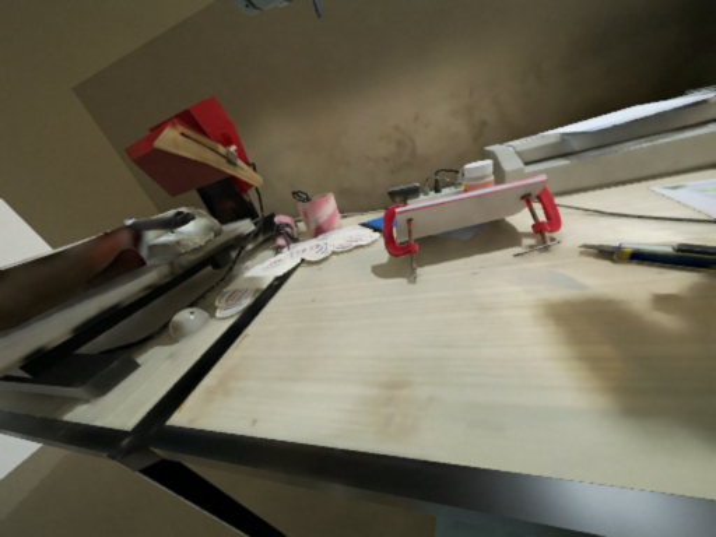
Operator: What distance separates the spot at [258, 312] from the camera?
Robot: About 38.6 centimetres
Operator: Judge whether the pink tape roll seen at [327, 204] lies more than 200 centimetres away from the camera.
Robot: Nope
Operator: Say the depth of the spot at [664, 73].
Robot: About 60.9 centimetres
Operator: Check: the red clamp seen at [388, 232] nearer than 20 centimetres to camera?
Robot: Nope
Operator: Please report the distance between the lens and the spot at [153, 251].
Robot: About 40.4 centimetres
Operator: Distance of the spot at [2, 297] from the lens?
Robot: About 23.3 centimetres
Operator: Guess how far the spot at [504, 480] is from the lens.
Robot: About 13.3 centimetres
Operator: How far is the red clamp seen at [388, 232] away from the pink tape roll seen at [327, 204]?
Robot: About 34.0 centimetres
